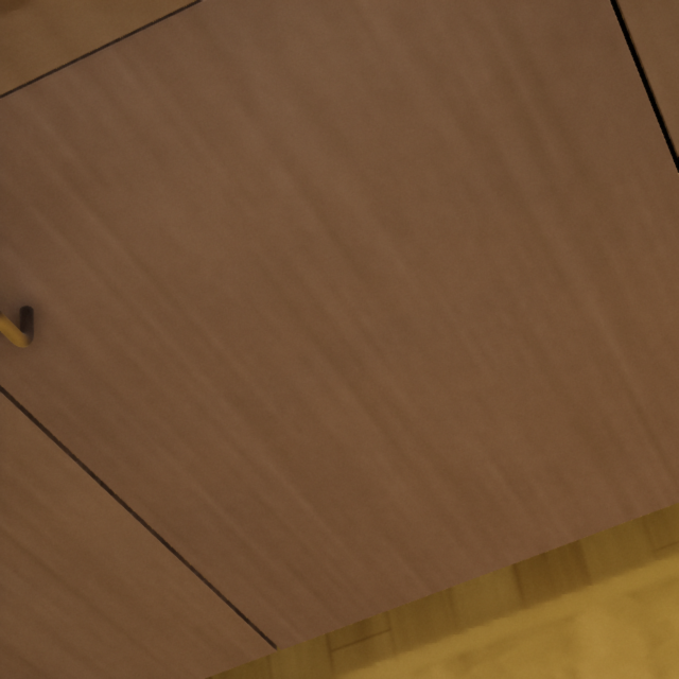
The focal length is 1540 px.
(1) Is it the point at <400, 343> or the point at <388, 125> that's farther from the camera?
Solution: point at <400, 343>
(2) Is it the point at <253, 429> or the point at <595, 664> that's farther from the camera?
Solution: point at <595, 664>
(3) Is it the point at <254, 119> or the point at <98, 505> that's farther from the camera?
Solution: point at <98, 505>
